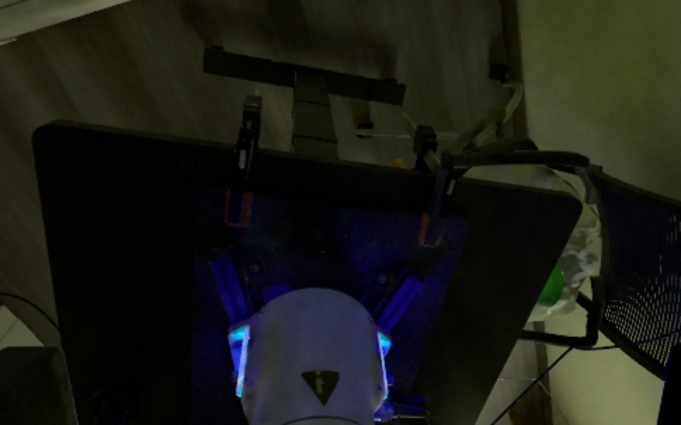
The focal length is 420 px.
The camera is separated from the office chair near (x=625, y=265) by 0.887m.
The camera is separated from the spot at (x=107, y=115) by 1.333m.
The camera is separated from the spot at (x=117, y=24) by 1.207m.
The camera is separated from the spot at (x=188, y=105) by 1.335m.
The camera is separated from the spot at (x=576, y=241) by 0.980m.
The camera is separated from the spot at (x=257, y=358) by 0.419m.
